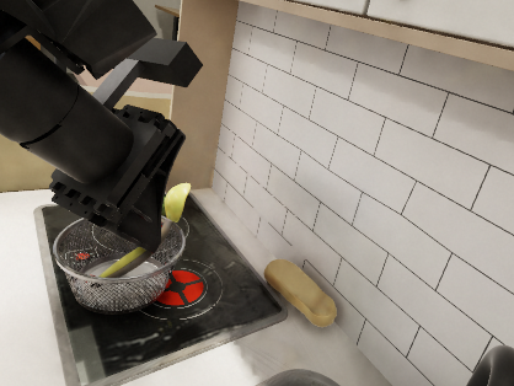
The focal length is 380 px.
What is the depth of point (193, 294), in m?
0.383
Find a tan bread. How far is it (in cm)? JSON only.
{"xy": [311, 303], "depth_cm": 38.5}
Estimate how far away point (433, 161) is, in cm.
29.7
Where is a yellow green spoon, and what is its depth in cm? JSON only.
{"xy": [176, 192], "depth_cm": 38.0}
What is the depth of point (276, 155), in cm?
46.4
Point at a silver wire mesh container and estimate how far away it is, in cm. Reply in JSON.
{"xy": [149, 269], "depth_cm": 39.8}
